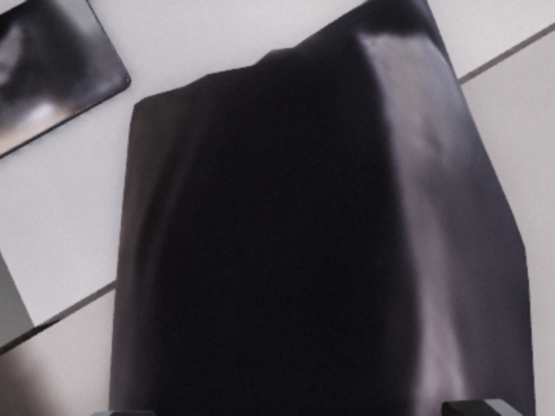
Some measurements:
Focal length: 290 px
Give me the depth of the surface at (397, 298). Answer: Approximately 0.088 meters.
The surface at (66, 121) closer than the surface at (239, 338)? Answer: No.
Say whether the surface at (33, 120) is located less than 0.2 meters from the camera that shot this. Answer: Yes.
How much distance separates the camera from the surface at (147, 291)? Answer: Approximately 0.112 meters.
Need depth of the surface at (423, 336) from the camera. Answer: Approximately 0.086 meters.
